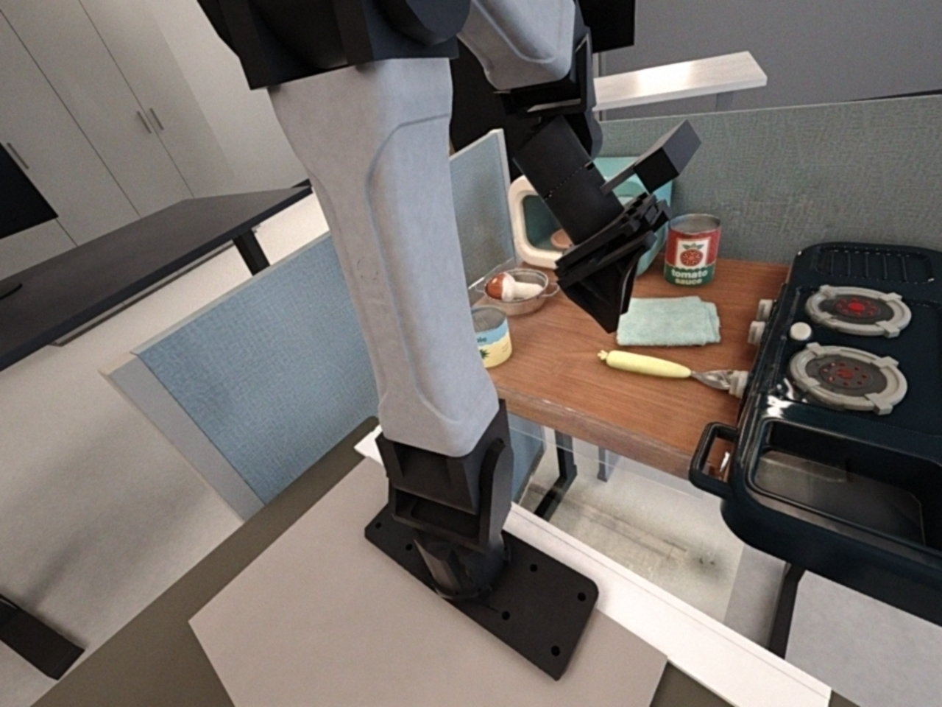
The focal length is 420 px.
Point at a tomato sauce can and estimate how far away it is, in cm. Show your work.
Location: (700, 230)
Edge pixels: (689, 287), (695, 214)
Size in pixels = √((695 − 689)² + (287 − 214)²) = 73 px
True size ≈ 10.4 cm
Distance from the camera = focal length × true size / size in pixels = 420 × 10.4 / 73 = 59.8 cm
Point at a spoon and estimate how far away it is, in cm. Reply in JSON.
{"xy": [639, 364], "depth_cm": 48.2}
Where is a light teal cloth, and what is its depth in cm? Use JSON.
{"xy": [659, 319], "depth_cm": 54.3}
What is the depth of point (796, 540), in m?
0.29
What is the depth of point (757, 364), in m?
0.41
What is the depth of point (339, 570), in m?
0.37
